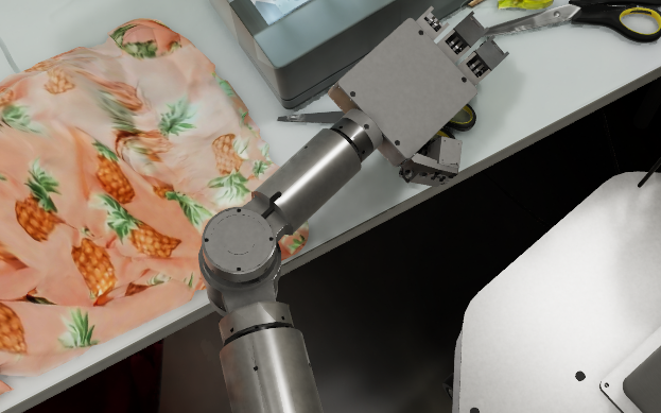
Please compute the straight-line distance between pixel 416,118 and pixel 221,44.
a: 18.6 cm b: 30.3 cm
b

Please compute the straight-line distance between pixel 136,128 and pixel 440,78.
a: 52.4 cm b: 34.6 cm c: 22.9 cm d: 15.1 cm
b

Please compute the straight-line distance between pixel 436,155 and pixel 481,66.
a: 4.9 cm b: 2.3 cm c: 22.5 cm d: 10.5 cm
d

